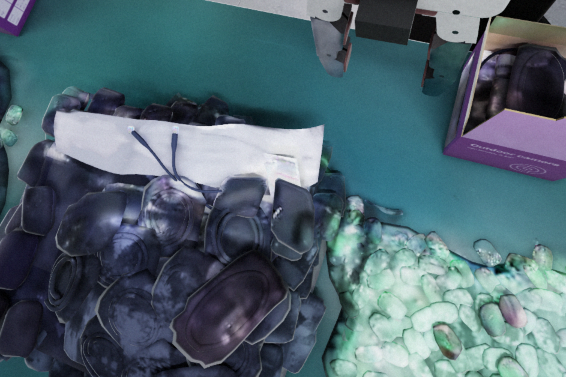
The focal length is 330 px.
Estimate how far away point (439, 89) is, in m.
0.377
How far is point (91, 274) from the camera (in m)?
0.439
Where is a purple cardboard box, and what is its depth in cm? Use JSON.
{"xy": [545, 141], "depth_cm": 38.1}
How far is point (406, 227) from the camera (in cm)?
56.2
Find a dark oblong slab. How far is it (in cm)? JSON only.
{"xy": [251, 292], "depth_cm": 40.3}
